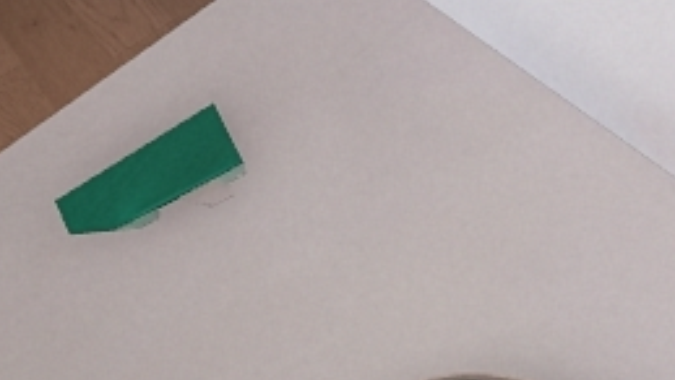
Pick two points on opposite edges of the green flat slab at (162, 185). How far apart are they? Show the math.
True span: about 13.8 cm
Endpoints: (81, 234), (233, 143)
Span in pixels = sqrt((233 - 81)^2 + (234 - 143)^2) = 177 px
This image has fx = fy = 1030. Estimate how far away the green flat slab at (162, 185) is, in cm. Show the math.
Distance from the camera = focal length * true span / span in pixels = 1030 * 13.8 / 177 = 80.3 cm
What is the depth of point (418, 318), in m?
0.705
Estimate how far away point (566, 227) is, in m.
0.720
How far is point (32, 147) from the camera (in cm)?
86.7
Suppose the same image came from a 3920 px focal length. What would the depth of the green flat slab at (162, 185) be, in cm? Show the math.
Distance from the camera = focal length * true span / span in pixels = 3920 * 13.8 / 177 = 305.6 cm
